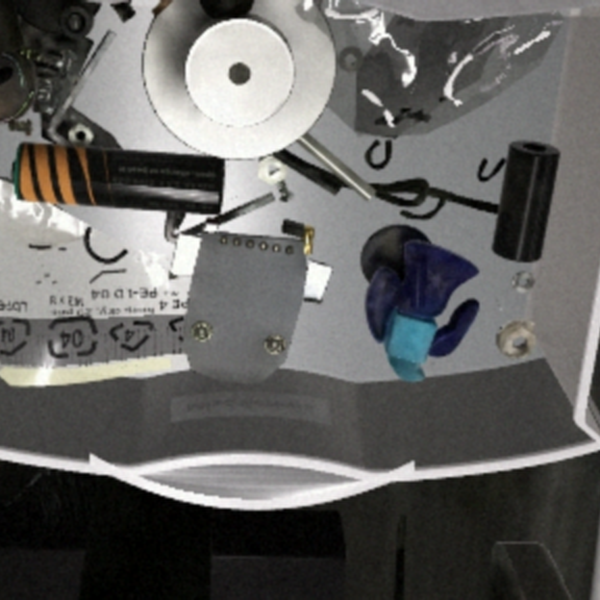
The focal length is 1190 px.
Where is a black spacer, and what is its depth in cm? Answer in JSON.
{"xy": [532, 182], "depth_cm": 27.9}
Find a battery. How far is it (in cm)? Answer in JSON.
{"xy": [101, 184], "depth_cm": 27.9}
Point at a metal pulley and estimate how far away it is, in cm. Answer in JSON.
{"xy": [263, 103], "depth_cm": 26.6}
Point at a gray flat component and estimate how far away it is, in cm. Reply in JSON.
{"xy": [242, 303], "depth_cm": 28.8}
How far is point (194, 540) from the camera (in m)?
0.86
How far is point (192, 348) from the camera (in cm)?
29.4
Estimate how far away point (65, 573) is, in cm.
127.5
